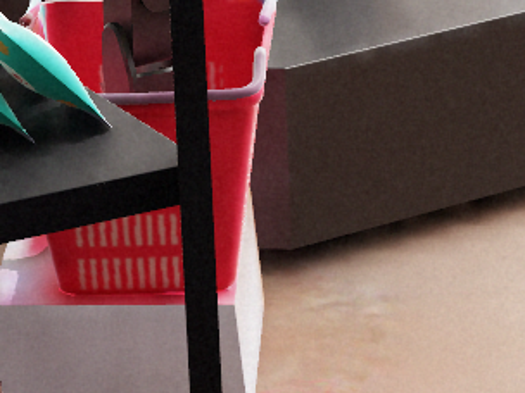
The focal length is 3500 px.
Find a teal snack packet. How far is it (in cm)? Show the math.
Pixel: (56, 80)
Edges: (36, 92), (63, 59)
Size in pixels = √((63 - 36)² + (92 - 59)²) = 43 px
Real size ≈ 3.7 cm
Distance from the camera = focal length × real size / size in pixels = 3500 × 3.7 / 43 = 301.2 cm
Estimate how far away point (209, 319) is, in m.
2.93
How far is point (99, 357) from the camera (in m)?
3.43
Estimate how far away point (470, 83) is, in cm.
390.2
